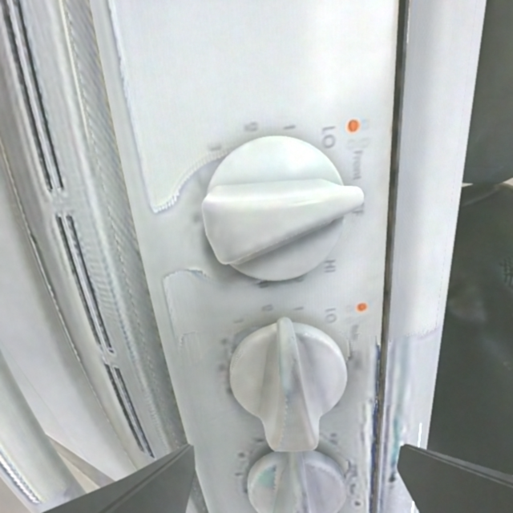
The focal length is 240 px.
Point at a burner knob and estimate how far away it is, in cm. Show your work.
Pixel: (271, 185)
Edges: (237, 269), (314, 146)
Size in pixels = √((314 − 237)² + (269 − 146)²) = 145 px
Actual size ≈ 4.9 cm
Distance from the camera = focal length × actual size / size in pixels = 240 × 4.9 / 145 = 8.1 cm
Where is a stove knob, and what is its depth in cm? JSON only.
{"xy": [283, 395], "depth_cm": 8.0}
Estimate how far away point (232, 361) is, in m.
0.10
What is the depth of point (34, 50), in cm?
9.7
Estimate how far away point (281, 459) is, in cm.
11.4
